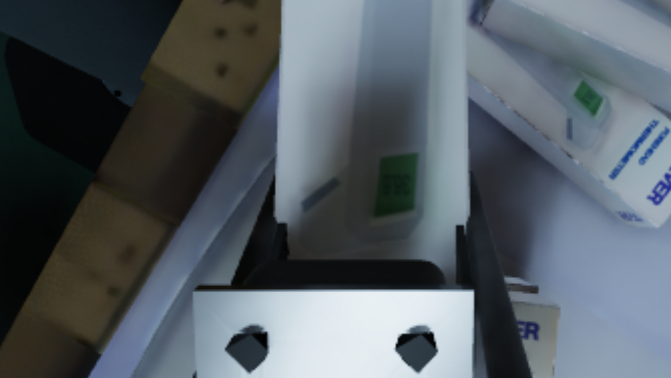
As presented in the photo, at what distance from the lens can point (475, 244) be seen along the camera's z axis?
0.477ft

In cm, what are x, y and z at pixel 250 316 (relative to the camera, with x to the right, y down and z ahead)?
(-0.8, 1.2, 6.7)

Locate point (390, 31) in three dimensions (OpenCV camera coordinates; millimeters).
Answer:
(14, -38, 163)

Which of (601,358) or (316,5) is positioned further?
(601,358)

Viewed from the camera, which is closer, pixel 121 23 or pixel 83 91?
pixel 121 23

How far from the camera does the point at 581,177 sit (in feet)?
1.097

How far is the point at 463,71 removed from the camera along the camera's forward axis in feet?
0.524

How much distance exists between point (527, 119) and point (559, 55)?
33mm

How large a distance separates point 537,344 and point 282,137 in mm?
158

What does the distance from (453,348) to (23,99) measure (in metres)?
1.170

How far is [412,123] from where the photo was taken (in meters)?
0.159

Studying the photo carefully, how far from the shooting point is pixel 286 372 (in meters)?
0.067

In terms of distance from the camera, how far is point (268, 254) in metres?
0.148

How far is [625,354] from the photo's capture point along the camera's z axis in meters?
0.350

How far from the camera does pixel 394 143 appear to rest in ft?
0.519

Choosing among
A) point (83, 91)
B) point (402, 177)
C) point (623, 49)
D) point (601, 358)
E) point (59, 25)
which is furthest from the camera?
point (83, 91)

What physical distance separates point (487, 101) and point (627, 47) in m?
0.082
